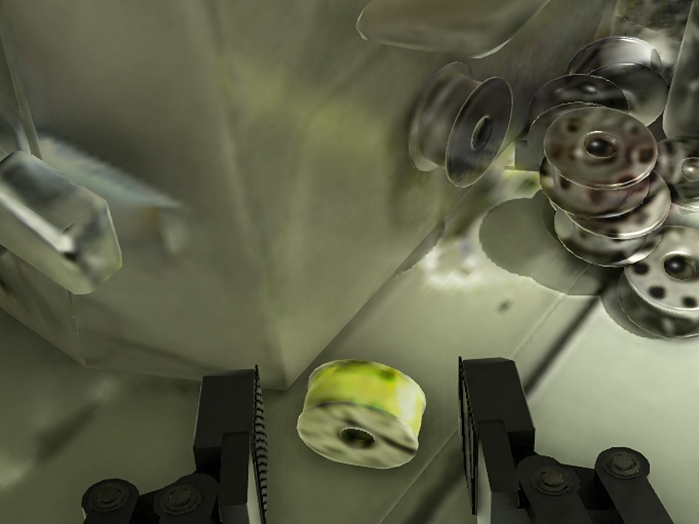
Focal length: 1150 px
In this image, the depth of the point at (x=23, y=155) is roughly 6.1 inches.
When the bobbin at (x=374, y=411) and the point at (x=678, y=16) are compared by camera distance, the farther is the point at (x=678, y=16).
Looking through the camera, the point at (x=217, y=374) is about 6.9 inches away.
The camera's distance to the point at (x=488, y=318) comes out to 8.6 inches.
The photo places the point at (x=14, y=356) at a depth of 8.5 inches.
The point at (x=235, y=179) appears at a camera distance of 6.6 inches.
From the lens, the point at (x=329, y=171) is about 7.3 inches away.
